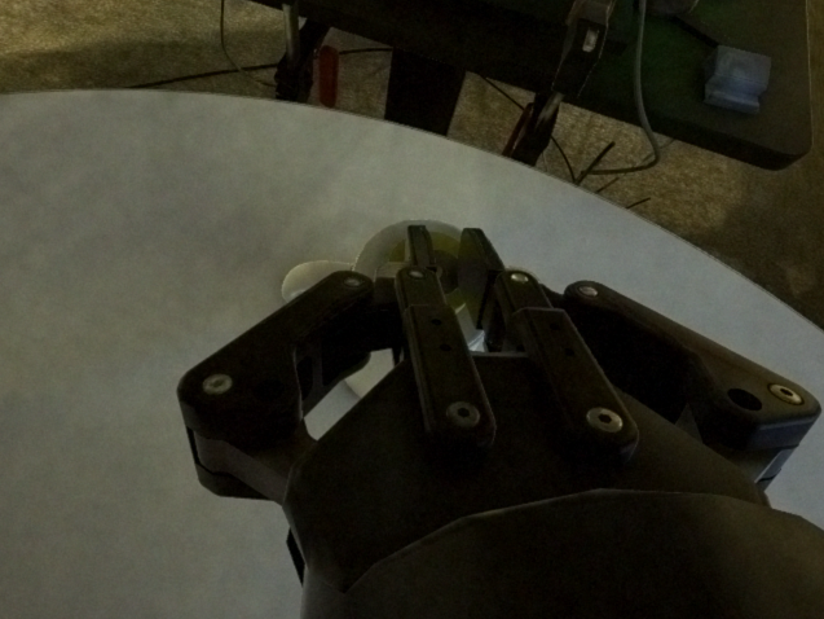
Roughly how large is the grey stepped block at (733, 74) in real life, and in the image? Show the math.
Actual size ≈ 4.6 cm
Edge pixels: (726, 107), (740, 50)
Size in the image = sqrt((740 - 726)^2 + (107 - 50)^2) = 59 px
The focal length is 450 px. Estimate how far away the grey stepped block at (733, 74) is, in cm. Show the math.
Depth = focal length * actual size / size in the image = 450 * 4.6 / 59 = 35.1 cm
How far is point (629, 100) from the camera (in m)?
0.36
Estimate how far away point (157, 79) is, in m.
1.25
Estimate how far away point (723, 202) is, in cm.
125.4
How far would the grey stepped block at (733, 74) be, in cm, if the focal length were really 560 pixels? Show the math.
Depth = focal length * actual size / size in the image = 560 * 4.6 / 59 = 43.7 cm
